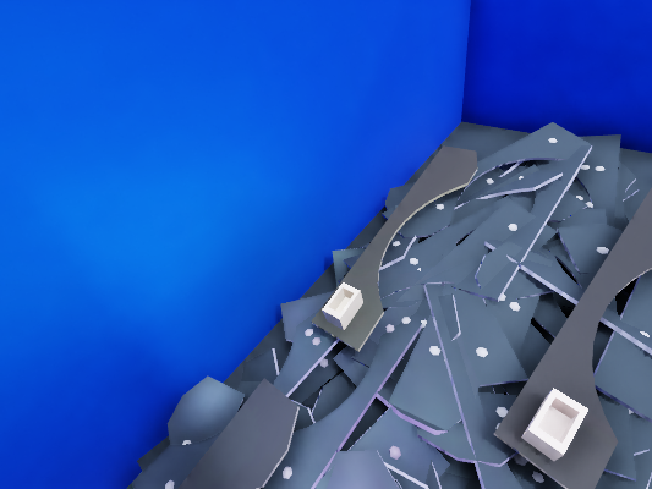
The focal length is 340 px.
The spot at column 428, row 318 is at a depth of 64 mm.
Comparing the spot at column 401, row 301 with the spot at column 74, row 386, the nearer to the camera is the spot at column 74, row 386.
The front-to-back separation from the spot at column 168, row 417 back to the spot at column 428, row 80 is 24 mm.
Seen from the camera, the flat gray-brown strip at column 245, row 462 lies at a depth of 50 mm.
